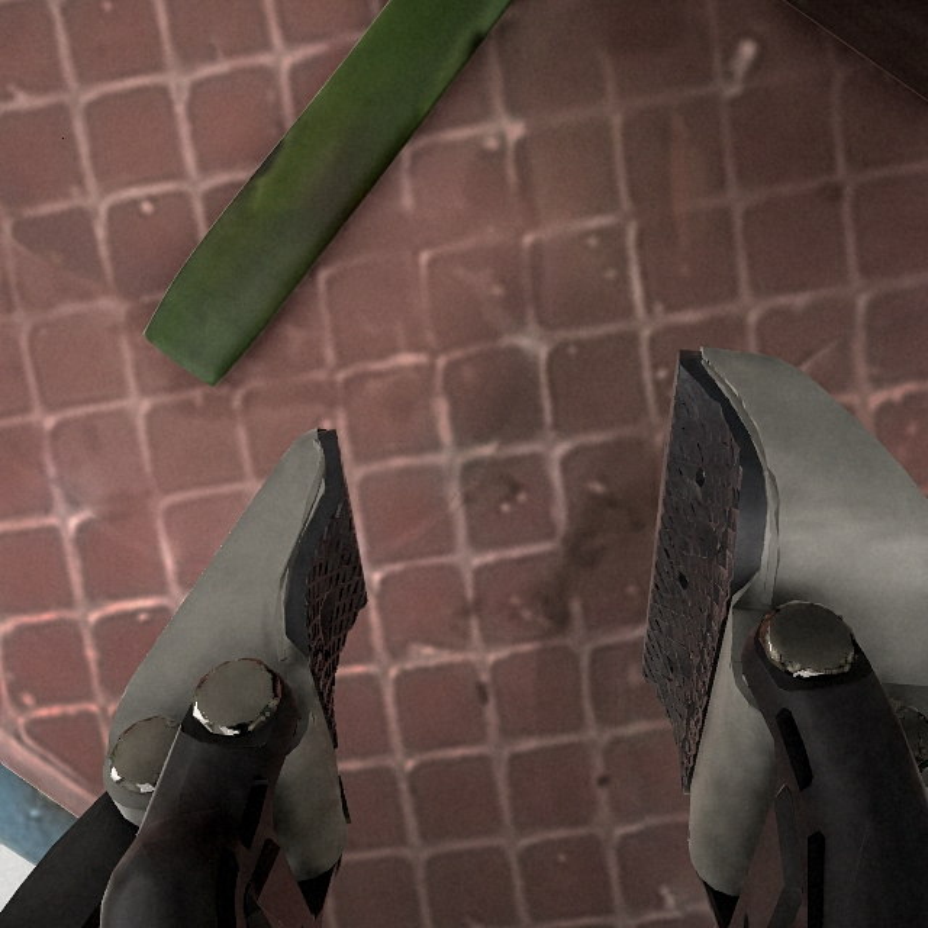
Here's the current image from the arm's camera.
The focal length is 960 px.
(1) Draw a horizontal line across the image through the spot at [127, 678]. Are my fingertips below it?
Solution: No.
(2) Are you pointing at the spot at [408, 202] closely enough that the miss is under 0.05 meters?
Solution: Yes
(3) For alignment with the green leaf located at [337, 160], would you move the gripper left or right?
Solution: In the photo, the green leaf located at [337, 160] is found to the left of the gripper.
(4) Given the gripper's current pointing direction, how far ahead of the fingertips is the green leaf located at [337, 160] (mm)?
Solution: The along-axis distance from the fingertips to the green leaf located at [337, 160] works out to 92 millimeters.
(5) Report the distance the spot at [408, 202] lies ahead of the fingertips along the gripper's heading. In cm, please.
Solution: Along the gripper's pointing direction, the spot at [408, 202] lies ahead of the fingertips by 9.0 centimeters.
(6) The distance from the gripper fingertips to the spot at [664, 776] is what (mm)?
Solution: Distance from the claw tips to the spot at [664, 776] is estimated at 124 millimeters.
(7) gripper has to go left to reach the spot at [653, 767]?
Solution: No
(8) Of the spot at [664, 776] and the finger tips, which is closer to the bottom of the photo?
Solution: The spot at [664, 776] is closer to the bottom edge than the finger tips.
